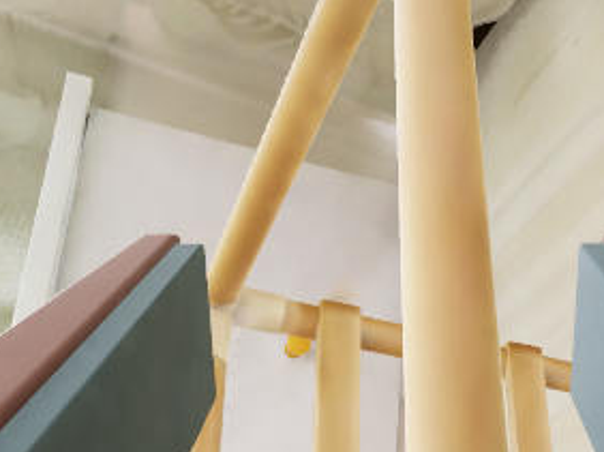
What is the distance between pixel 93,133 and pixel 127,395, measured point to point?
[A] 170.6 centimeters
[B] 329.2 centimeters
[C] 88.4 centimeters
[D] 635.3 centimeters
[C]

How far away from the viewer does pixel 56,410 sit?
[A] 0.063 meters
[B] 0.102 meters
[A]

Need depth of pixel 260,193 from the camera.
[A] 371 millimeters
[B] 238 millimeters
[A]

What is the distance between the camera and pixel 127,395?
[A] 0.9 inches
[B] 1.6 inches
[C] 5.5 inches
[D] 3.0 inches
[D]

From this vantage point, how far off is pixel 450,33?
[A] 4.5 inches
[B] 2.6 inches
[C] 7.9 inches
[C]

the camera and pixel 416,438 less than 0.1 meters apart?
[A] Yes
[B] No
[B]

